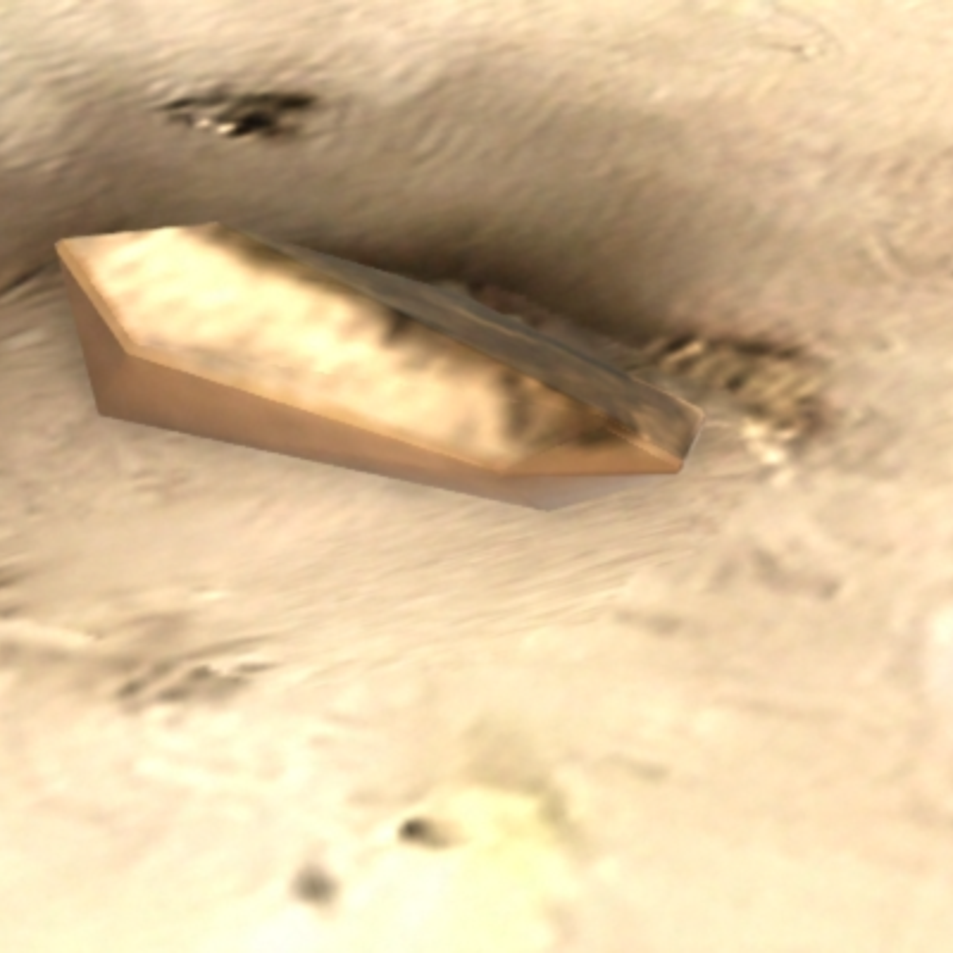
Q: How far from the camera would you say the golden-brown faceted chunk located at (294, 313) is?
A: approx. 0.784 metres
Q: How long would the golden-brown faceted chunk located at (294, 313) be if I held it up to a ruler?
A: approx. 0.219 metres
